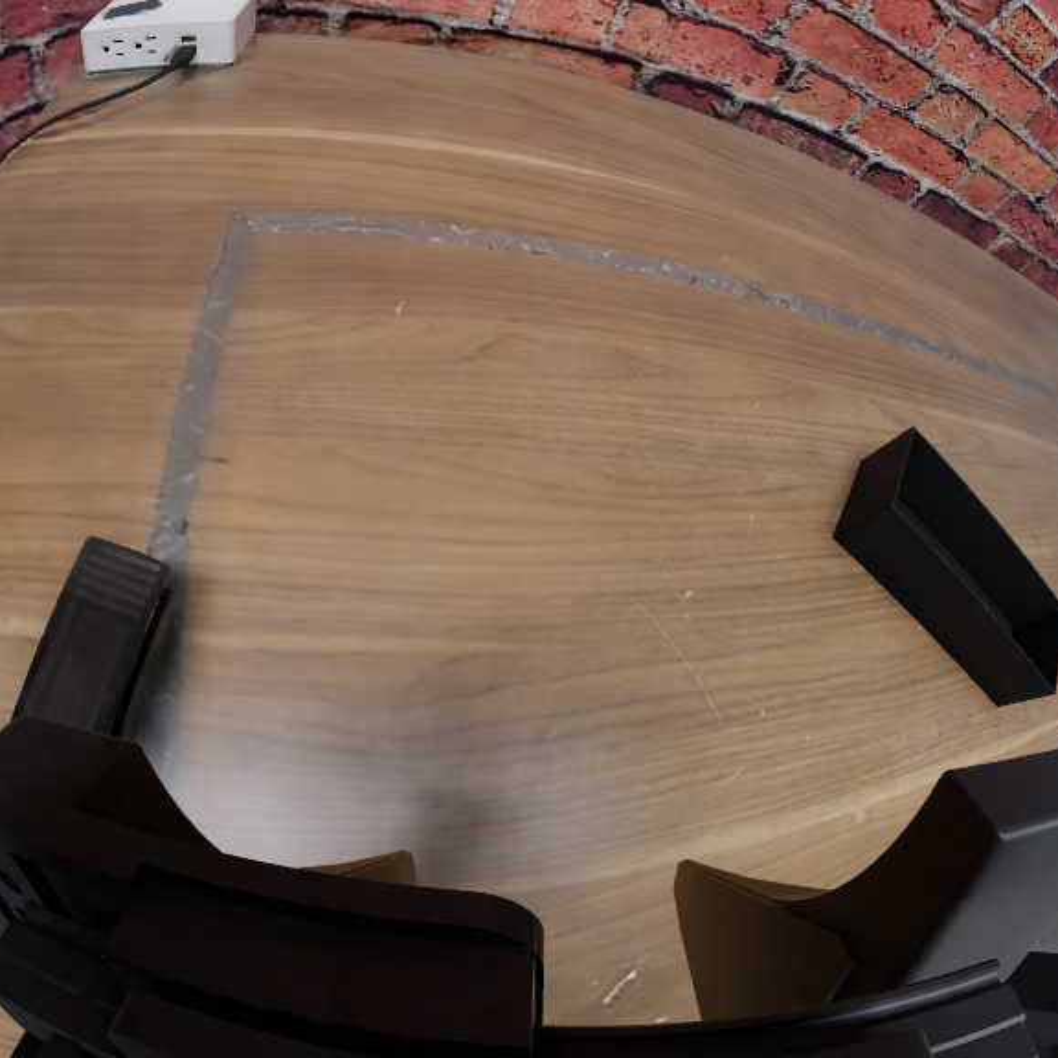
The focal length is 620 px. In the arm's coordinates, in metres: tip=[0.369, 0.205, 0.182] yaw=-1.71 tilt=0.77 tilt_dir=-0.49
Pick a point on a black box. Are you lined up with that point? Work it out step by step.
Black box: at (897, 504)
Where the gripper would land if lowered vertically: (469, 830)
Gap right in the image ≈ 0.283 m
Gap up in the image ≈ 0.198 m
Image right, in the arm's axes = (cos(yaw), sin(yaw)) = (cos(-1.71), sin(-1.71)) = (-0.139, -0.990)
Image up, in the arm's axes = (-sin(yaw), cos(yaw)) = (0.990, -0.139)
Move = gap right * image right + gap up * image up = 0.283 * (-0.139, -0.990) + 0.198 * (0.990, -0.139) = (0.157, -0.308) m
New position = tip + move = (0.369, 0.205) + (0.157, -0.308) = (0.526, -0.103) m
Length of the move = sqrt(0.157^2 + (-0.308)^2) = 0.346 m
Lined up (within 0.02 m)? 0.346 >= 0.02, so no
